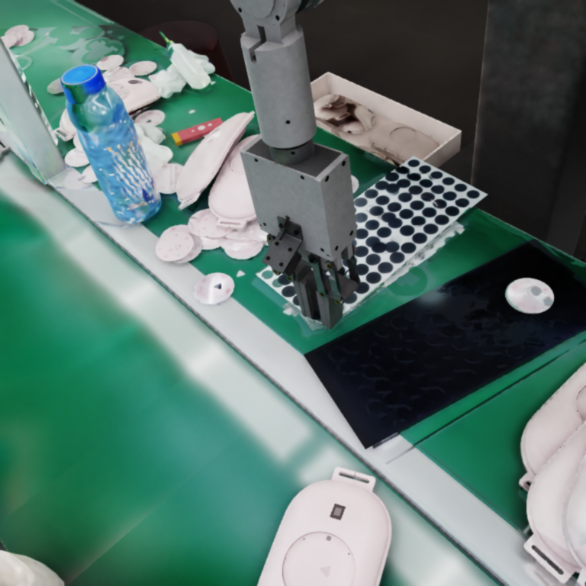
The pink housing at (346, 540) and the black sheet at (425, 365) differ in depth, and the closer of them is the pink housing.
The estimated width of the blue water bottle at (131, 188) is 68 mm.
Straight-line distance, the pink housing at (346, 540) to the blue water bottle at (131, 188): 512 mm.
The blue water bottle at (131, 188) sits 816 mm from the camera.
